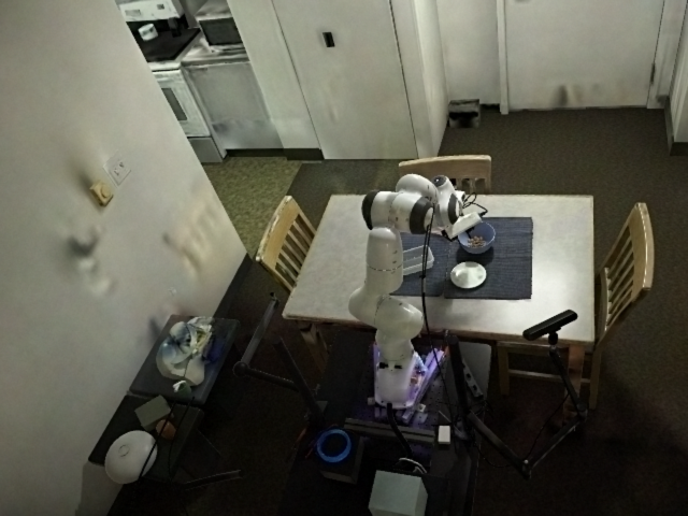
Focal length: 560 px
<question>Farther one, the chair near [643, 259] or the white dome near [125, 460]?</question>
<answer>Probably the white dome.</answer>
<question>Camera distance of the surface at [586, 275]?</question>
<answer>Depth: 213 centimeters.</answer>
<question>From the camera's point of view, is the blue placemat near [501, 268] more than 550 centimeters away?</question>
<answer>nope</answer>
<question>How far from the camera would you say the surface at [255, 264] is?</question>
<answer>It's about 371 centimeters away.</answer>
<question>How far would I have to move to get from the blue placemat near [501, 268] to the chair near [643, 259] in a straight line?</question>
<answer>About 50 centimeters.</answer>
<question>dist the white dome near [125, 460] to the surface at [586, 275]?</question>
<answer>Roughly 200 centimeters in a straight line.</answer>
